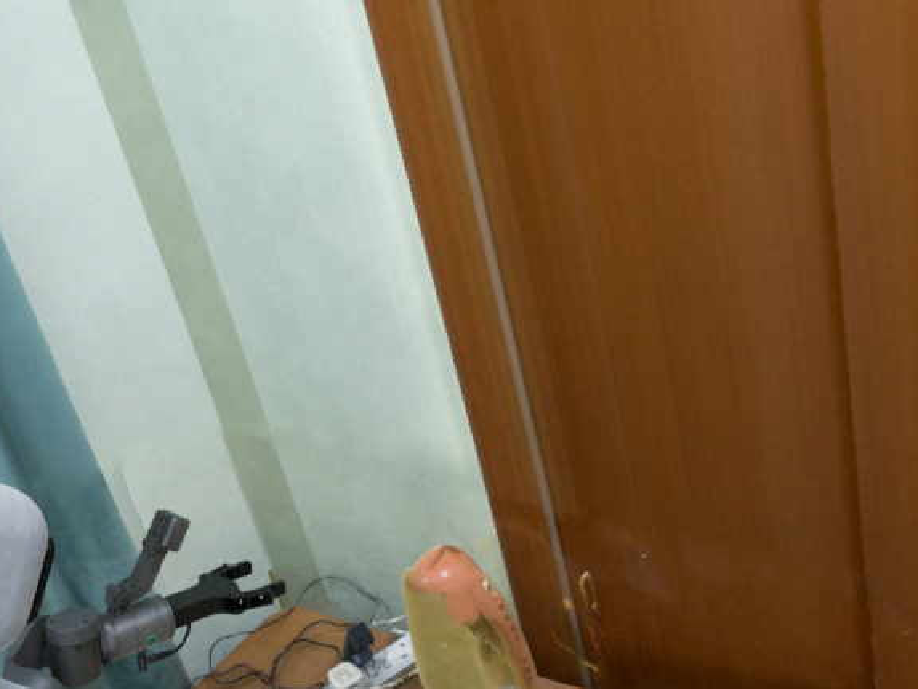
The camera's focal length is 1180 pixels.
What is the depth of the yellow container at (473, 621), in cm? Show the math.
Physical size ≈ 13.4 cm
Edge pixels: (410, 638), (512, 612)
Apparent size = √((512 - 410)² + (638 - 612)²) = 105 px
Depth = focal length × physical size / apparent size = 1180 × 13.4 / 105 = 150.6 cm
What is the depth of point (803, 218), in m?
1.117
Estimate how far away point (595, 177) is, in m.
1.212
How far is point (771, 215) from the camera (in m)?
1.132
